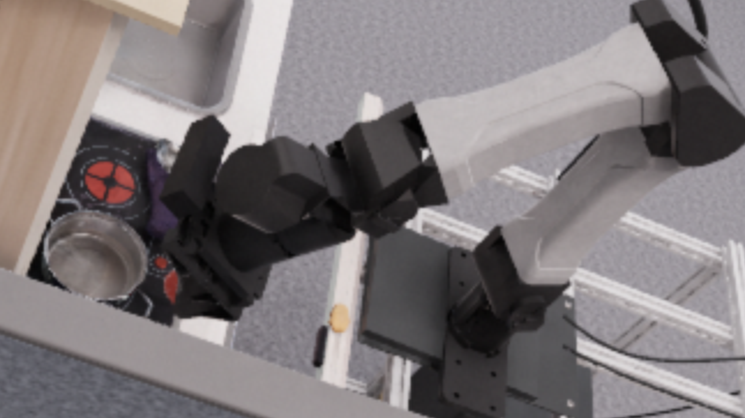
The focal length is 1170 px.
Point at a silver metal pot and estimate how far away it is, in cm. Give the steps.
Pixel: (102, 273)
Endpoints: (46, 237), (147, 272)
Apparent size = √((147 - 46)² + (272 - 237)²) = 107 px
Actual size ≈ 10.1 cm
Distance from the camera = focal length · actual size / apparent size = 1170 · 10.1 / 107 = 110.4 cm
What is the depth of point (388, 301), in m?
1.208
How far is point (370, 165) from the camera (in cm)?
89.6
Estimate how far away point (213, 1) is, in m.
1.443
